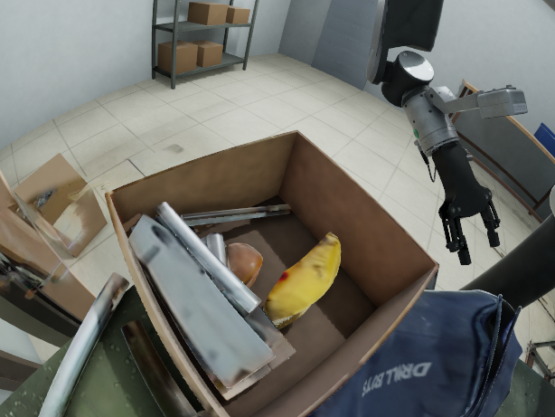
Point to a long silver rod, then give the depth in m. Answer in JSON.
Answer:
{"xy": [211, 260], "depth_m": 0.136}

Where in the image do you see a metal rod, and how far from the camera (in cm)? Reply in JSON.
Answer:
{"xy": [98, 316], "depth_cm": 13.0}

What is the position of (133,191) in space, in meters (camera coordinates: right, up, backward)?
(-0.084, 0.010, -0.131)

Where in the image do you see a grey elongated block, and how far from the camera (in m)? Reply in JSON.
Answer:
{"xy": [160, 266], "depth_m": 0.125}

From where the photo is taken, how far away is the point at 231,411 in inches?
4.79

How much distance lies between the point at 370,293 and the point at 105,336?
0.21m

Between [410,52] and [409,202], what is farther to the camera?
[409,202]

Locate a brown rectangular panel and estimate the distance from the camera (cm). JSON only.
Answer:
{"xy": [50, 204], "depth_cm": 72.9}

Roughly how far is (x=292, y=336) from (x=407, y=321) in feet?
0.30

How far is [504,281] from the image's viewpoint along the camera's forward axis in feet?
1.14

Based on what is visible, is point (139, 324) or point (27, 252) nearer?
point (139, 324)

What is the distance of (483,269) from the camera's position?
1359 mm

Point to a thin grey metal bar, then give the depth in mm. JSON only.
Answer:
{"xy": [212, 218], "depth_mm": 182}

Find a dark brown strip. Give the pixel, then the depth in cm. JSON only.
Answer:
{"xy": [161, 387], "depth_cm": 10.3}

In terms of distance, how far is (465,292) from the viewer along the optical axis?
173 mm

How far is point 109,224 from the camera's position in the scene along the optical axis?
1023mm

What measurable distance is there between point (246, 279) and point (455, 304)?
177mm

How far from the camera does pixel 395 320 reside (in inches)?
4.23

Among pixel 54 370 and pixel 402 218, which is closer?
pixel 54 370

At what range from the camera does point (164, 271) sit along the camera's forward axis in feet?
0.41

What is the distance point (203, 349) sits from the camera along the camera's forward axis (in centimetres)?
10.3

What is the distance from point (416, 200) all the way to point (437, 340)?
176.9cm

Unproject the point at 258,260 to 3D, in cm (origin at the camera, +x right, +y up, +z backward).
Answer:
(-1.3, -3.5, -16.8)
